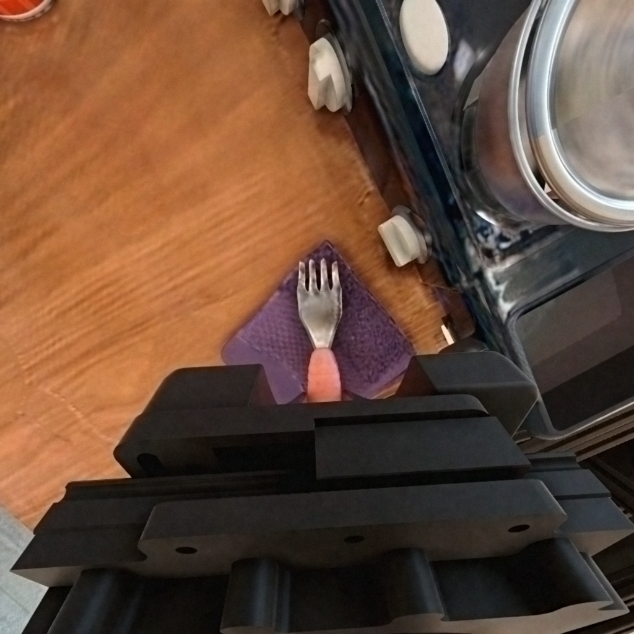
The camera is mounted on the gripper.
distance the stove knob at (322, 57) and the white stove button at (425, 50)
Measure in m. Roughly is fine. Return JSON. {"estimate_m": 0.05}
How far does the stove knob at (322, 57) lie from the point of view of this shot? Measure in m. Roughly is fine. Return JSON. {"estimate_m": 0.11}
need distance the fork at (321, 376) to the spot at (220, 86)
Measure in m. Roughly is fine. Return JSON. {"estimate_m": 0.18}
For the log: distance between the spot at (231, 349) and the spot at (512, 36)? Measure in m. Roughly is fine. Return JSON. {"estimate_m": 0.19}
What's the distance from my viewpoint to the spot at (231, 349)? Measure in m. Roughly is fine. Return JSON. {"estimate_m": 0.17}
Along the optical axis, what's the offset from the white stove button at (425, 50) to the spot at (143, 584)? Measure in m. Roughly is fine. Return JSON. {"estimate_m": -0.07}
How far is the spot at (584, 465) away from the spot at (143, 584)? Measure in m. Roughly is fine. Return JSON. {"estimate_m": 0.42}
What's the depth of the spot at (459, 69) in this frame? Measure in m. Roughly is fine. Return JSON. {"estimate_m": 0.11}
